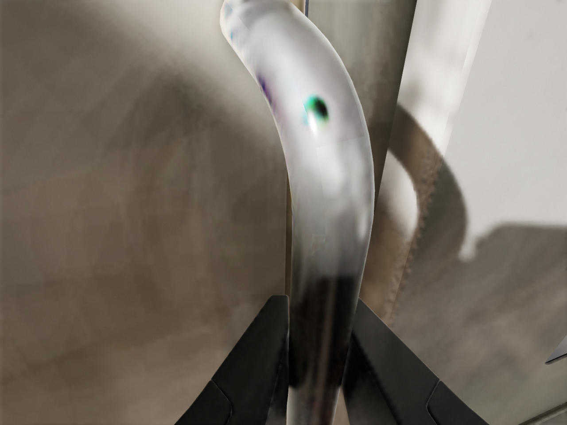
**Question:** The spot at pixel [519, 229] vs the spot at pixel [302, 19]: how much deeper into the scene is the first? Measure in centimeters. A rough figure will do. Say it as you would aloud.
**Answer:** ten centimetres

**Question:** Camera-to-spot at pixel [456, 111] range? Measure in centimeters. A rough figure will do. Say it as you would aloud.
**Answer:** twelve centimetres

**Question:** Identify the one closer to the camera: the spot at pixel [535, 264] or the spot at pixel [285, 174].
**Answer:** the spot at pixel [285, 174]

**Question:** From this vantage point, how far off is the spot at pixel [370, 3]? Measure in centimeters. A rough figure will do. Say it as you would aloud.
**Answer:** thirteen centimetres

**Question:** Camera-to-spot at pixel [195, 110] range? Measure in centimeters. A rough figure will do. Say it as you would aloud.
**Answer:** nine centimetres

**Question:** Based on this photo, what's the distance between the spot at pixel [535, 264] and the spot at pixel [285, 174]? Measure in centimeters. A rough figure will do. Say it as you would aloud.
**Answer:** fourteen centimetres

